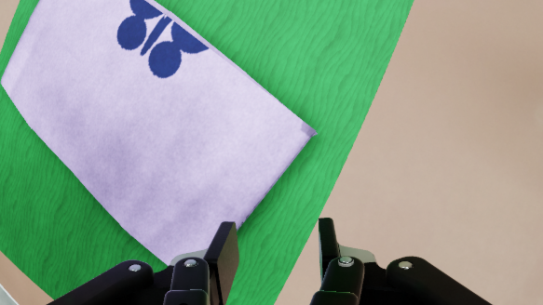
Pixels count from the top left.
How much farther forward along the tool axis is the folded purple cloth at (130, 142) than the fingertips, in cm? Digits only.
10.4
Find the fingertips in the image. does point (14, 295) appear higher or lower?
lower
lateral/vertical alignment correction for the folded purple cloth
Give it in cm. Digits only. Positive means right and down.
[-12.0, -1.9]
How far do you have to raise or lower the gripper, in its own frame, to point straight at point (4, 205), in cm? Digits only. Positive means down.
6.4
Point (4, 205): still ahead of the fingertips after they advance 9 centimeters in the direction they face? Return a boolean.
true
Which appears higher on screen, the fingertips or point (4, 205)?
point (4, 205)
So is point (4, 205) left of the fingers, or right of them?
left
